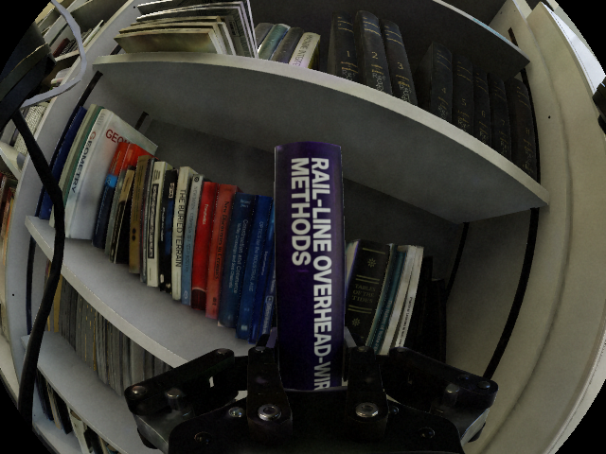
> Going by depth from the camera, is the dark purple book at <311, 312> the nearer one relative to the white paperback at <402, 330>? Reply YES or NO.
YES
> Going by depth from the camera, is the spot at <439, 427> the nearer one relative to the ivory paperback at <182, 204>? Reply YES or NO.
YES
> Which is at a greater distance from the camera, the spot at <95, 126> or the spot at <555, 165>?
the spot at <95, 126>
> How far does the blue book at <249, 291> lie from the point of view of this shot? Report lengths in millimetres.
340 millimetres
